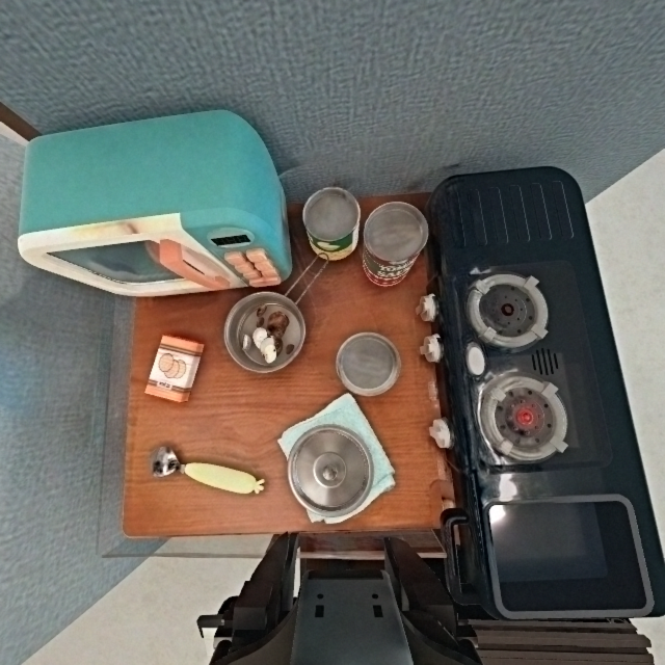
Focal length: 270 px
> If you stretched a string from the silver pot lid at (337, 459) straight to the point at (358, 269), how long would it be, in cm? Round it. Return JSON.
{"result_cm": 23}
> Could you work out the distance between the light teal cloth at (347, 408) and the yellow green handled utensil at (233, 478), in cm? Round it. Return JSON.
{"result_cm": 15}
> The light teal cloth at (347, 408) is how far from the camera, in cm? Round it. Return JSON.
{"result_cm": 32}
> How far does the black toy stove at (573, 440) lie from the point of view of this shot, in cm? Round it. Return JSON.
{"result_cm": 27}
> How far are the point at (136, 112) and the black toy stove at (573, 440) from each other, in cm? Round it. Return JSON.
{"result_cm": 52}
> Which has the larger depth value, the silver pot lid at (337, 459) or the point at (267, 179)? Return JSON.
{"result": "silver pot lid at (337, 459)"}
> Looking at this photo, what's the depth of the yellow green handled utensil at (233, 478), in cm? Round it. Return JSON.
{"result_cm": 31}
> Distance of the point at (466, 534) from camera < 20 centimeters? Return JSON.
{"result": false}
